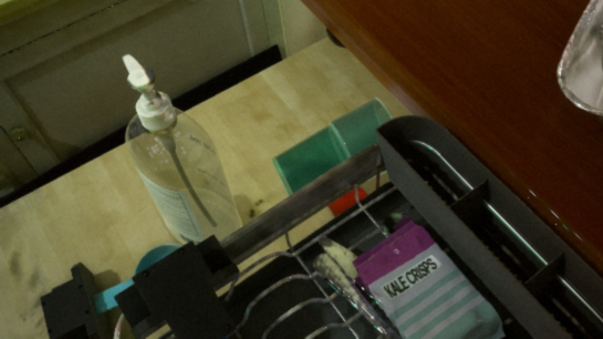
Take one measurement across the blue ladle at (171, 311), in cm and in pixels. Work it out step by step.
Actual span: about 9.9 cm
Endpoints: (134, 335), (239, 270)
Span in pixels = sqrt((239 - 134)^2 + (335 - 270)^2) = 123 px
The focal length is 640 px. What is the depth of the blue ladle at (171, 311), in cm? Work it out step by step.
Distance = focal length * actual span / span in pixels = 640 * 9.9 / 123 = 51.5 cm
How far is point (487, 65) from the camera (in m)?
0.68
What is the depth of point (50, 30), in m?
1.13
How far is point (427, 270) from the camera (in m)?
0.61
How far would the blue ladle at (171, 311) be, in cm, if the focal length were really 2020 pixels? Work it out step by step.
Distance = focal length * actual span / span in pixels = 2020 * 9.9 / 123 = 162.6 cm
